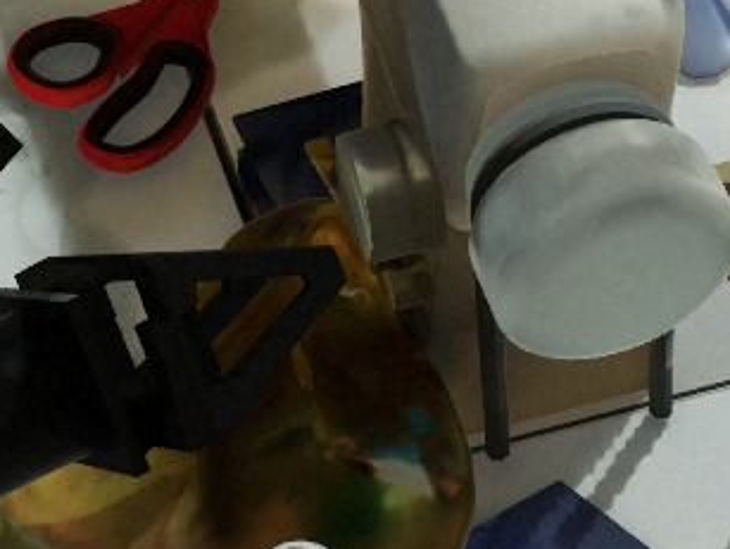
[request] Estimate depth: the point at x=350, y=455. In centimetres, please. Digits only.
[reply] 118.7
[request] Between the short cylindrical knob at pixel x=388, y=184 and the red scissors at pixel x=186, y=22, which is nearer the lens?
[reply] short cylindrical knob
[request] Need depth of the handwheel at pixel x=628, y=234 from the camera. In centimetres, please. Digits only.
[reply] 107.8
[request] Tell me how much more distant the point at x=253, y=307 is than the point at x=160, y=279. In centimetres, please. Digits only.
[reply] 18.9
